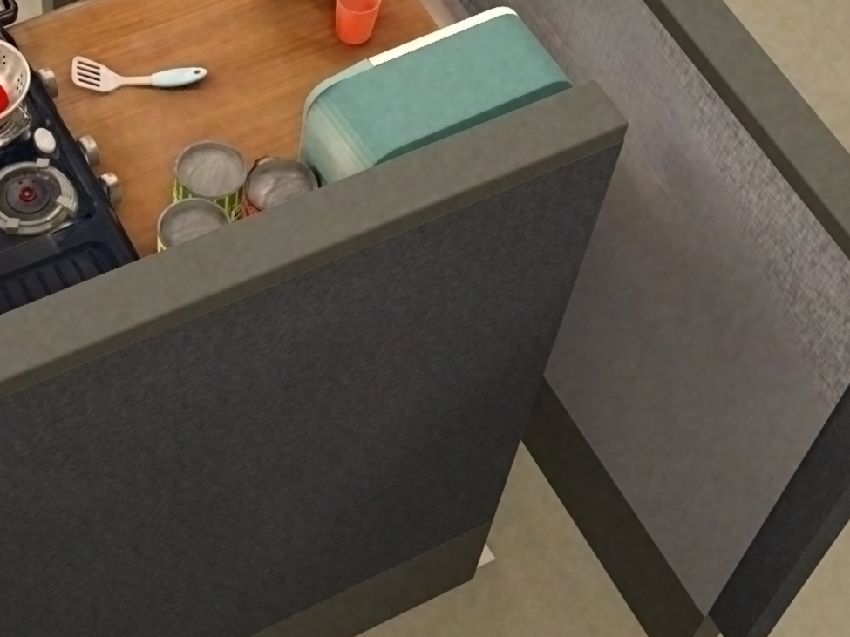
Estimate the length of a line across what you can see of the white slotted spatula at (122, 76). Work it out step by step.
True size ≈ 10.7 cm
Edge pixels: (71, 72), (187, 83)
Size in the image = √((187 − 71)² + (83 − 72)²) = 117 px
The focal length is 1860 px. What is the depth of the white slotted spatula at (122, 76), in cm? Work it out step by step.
Depth = focal length × true size / size in the image = 1860 × 10.7 / 117 = 170.1 cm
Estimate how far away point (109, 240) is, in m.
1.581
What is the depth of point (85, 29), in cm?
176.9
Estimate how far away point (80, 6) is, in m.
1.784
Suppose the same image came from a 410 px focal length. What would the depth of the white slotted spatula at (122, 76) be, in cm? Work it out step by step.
Depth = focal length × true size / size in the image = 410 × 10.7 / 117 = 37.5 cm
